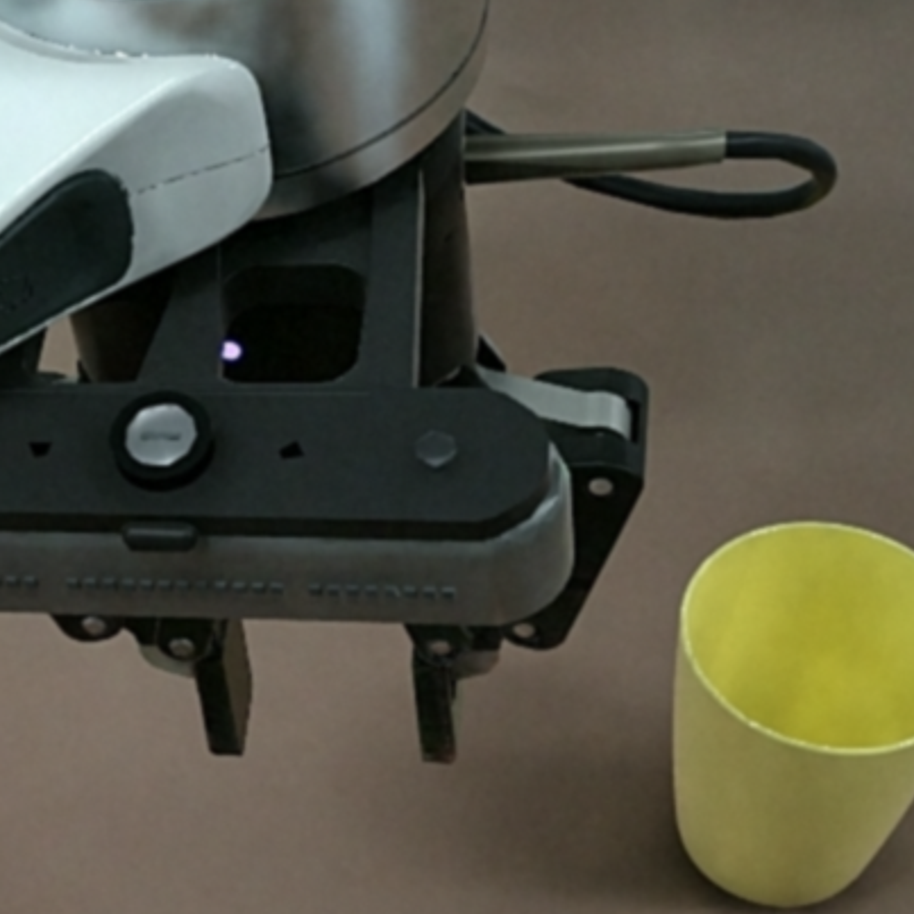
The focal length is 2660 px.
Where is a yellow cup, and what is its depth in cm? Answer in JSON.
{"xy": [772, 740], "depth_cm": 65.6}
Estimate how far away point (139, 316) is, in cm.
45.6
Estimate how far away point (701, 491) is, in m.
0.825
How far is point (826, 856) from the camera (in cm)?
69.7
